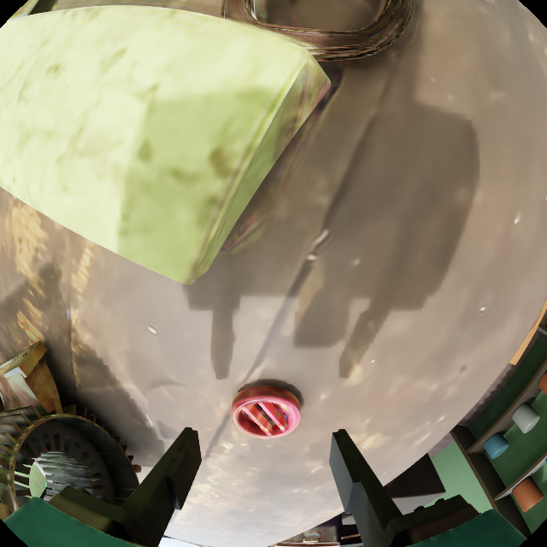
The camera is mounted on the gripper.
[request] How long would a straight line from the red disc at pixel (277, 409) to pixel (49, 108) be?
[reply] About 21.4cm.
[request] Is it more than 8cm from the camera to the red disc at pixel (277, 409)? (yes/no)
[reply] Yes.
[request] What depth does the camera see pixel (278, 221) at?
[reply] About 12.0cm.
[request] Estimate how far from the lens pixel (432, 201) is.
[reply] About 11.3cm.
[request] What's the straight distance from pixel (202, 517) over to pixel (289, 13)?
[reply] About 55.5cm.
